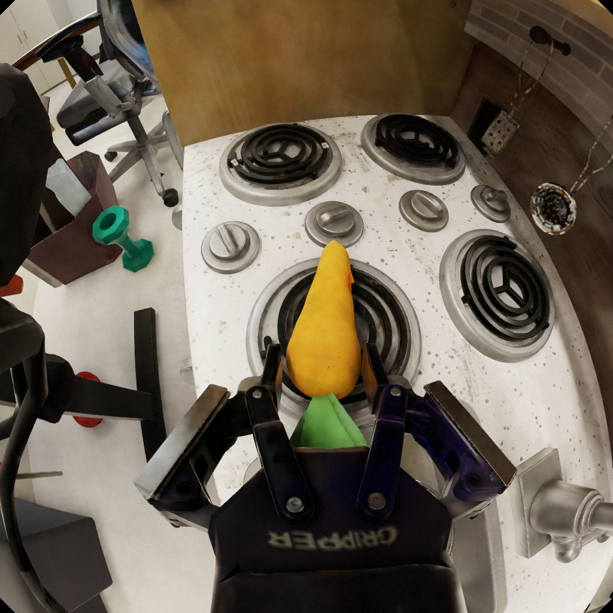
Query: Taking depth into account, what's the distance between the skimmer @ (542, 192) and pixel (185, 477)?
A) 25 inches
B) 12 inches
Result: B
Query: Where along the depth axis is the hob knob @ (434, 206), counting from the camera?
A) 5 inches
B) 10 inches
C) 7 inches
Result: B
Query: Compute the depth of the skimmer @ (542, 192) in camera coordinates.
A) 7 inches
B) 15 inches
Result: A
